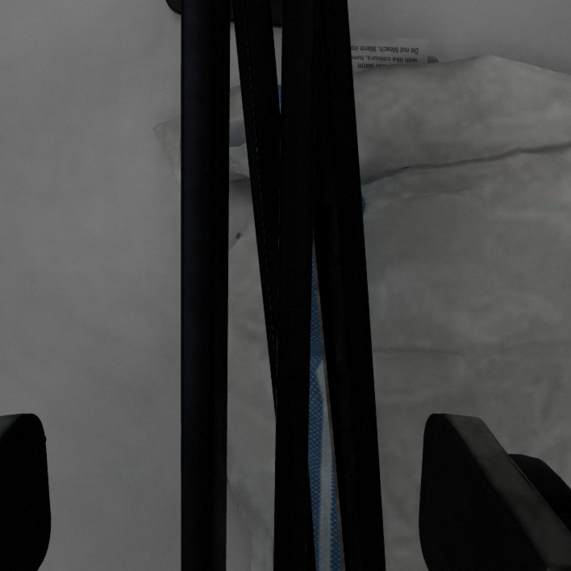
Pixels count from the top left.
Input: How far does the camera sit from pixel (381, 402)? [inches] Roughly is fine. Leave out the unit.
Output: 12
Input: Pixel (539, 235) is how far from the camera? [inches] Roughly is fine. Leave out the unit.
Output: 11
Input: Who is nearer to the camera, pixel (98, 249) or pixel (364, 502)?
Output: pixel (364, 502)
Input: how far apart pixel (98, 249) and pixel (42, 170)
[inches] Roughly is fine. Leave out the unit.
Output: 2
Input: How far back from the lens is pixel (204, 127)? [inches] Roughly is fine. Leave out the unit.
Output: 3
